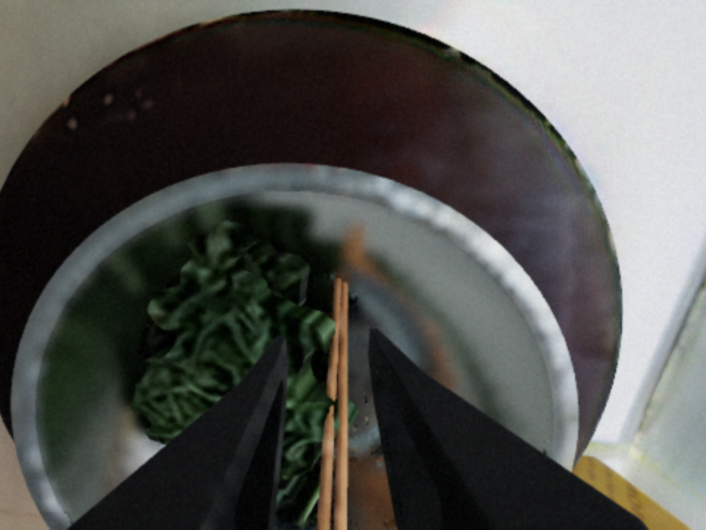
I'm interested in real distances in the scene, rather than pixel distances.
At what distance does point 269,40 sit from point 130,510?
173 mm

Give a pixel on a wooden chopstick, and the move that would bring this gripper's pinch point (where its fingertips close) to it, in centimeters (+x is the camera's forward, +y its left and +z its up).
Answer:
[325, 513], offset (2.8, 0.3, -8.6)

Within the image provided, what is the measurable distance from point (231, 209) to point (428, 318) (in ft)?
0.369

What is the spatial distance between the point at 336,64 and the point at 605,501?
6.60 inches

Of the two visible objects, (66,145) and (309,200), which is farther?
(66,145)

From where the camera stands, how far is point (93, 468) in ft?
0.410

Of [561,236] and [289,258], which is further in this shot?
[561,236]

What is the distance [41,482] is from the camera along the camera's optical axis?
10.6 cm

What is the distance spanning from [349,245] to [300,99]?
76 millimetres

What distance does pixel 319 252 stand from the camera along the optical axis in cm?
15.3

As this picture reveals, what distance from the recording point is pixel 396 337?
17.4 cm

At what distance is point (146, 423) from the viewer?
14.9cm

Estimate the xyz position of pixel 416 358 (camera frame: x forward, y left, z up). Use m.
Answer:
(0.175, -0.035, -0.053)

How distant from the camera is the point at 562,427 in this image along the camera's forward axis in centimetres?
12.2

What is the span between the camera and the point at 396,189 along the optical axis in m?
0.097

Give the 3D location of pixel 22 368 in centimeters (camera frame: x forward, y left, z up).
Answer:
(9.6, 12.1, -3.8)

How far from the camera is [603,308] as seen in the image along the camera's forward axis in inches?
7.26

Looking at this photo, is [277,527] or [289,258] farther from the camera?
[277,527]
